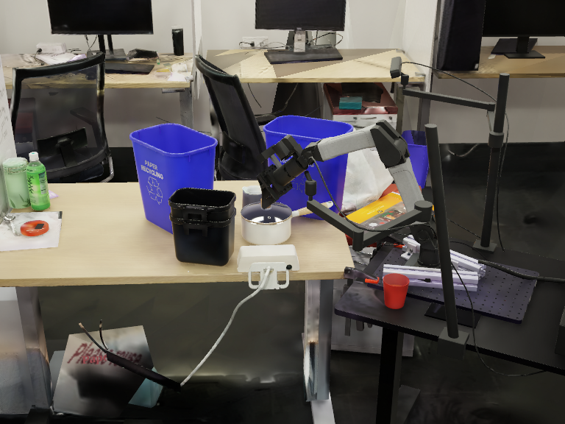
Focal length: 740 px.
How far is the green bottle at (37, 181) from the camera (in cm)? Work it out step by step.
Physical size ≈ 21.0 cm
Edges: (33, 152), (41, 210)
Size in pixels = √((41 − 33)² + (210 − 152)²) = 59 px
Distance from the camera = focal length × physical size / size in pixels = 740 × 21.0 / 59 = 263.4 cm
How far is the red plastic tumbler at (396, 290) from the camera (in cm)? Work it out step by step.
Physical size ≈ 10.3 cm
Edges: (396, 273), (396, 308)
Size in pixels = 308 − 273 = 35 px
Distance from the camera = focal length × physical size / size in pixels = 740 × 10.3 / 35 = 217.8 cm
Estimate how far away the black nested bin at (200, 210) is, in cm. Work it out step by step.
Physical size ≈ 19.8 cm
Edges: (168, 202), (234, 207)
Size in pixels = √((234 − 168)² + (207 − 202)²) = 66 px
Distance from the camera = focal length × physical size / size in pixels = 740 × 19.8 / 66 = 222.0 cm
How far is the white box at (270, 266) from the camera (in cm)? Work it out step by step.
Physical size ≈ 18.7 cm
Edges: (237, 268), (299, 265)
Size in pixels = √((299 − 237)² + (268 − 265)²) = 62 px
Distance from the camera = focal length × physical size / size in pixels = 740 × 18.7 / 62 = 223.2 cm
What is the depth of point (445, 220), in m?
1.815
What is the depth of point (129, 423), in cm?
268.6
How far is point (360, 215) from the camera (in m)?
2.950
